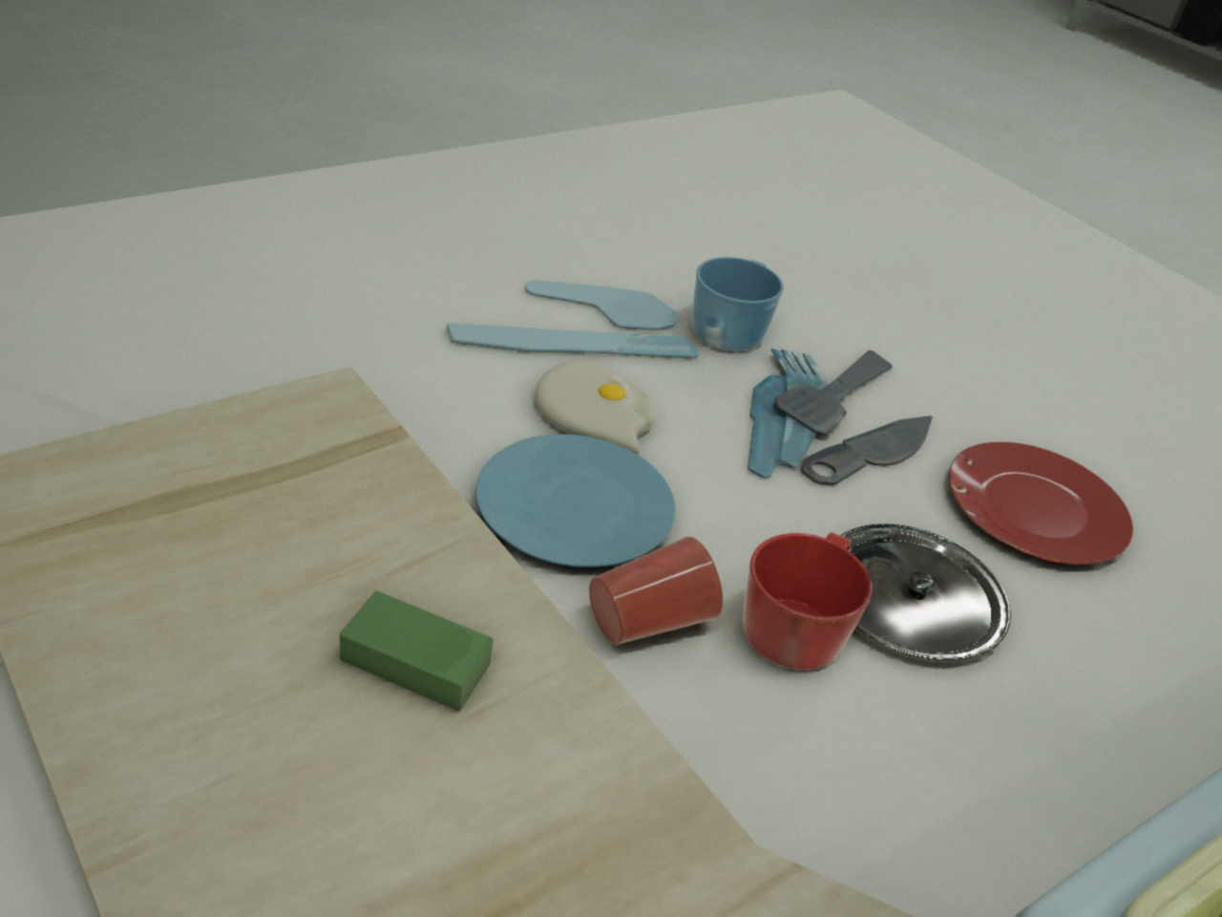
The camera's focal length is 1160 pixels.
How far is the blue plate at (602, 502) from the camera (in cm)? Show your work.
Real span ≈ 10.5 cm
Edges: (477, 481), (673, 520)
Span in pixels = √((673 - 477)² + (520 - 481)²) = 200 px
Depth = focal length · real span / span in pixels = 1160 · 10.5 / 200 = 60.9 cm
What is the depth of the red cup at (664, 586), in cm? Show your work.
Real span ≈ 6.2 cm
Edges: (591, 606), (717, 573)
Span in pixels = √((717 - 591)² + (606 - 573)²) = 130 px
Depth = focal length · real span / span in pixels = 1160 · 6.2 / 130 = 55.3 cm
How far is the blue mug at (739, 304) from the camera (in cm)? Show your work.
Real span ≈ 5.3 cm
Edges: (693, 299), (776, 309)
Span in pixels = √((776 - 693)² + (309 - 299)²) = 84 px
Depth = focal length · real span / span in pixels = 1160 · 5.3 / 84 = 73.2 cm
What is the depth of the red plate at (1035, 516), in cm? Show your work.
Real span ≈ 10.5 cm
Edges: (951, 464), (1130, 541)
Span in pixels = √((1130 - 951)² + (541 - 464)²) = 195 px
Depth = focal length · real span / span in pixels = 1160 · 10.5 / 195 = 62.5 cm
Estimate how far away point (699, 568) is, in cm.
53.3
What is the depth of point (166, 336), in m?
0.682
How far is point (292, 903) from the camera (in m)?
0.409
